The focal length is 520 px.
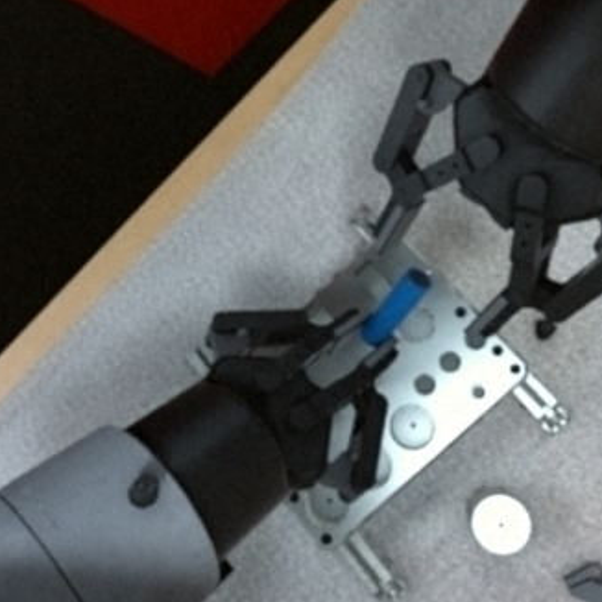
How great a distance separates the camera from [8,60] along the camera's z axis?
2.434 feet

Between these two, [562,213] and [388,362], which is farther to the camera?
[388,362]

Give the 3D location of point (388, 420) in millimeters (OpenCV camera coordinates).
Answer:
(81, 104, 453)

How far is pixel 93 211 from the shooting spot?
3.531ft

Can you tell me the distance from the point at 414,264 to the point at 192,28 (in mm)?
680

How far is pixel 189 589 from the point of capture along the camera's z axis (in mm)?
209

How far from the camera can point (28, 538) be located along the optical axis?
0.19 m

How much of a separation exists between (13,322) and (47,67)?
1.908 feet

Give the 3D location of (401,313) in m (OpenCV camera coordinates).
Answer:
(0.065, 0.007, 0.317)

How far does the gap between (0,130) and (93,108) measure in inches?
5.69

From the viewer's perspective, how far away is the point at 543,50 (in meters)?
0.18

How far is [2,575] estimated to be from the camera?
0.18m

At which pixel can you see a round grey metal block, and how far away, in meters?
(508, 525), 0.446 meters

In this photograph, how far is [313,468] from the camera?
10.52 inches

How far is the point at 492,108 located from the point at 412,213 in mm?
78

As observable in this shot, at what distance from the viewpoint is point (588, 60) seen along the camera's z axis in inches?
6.53
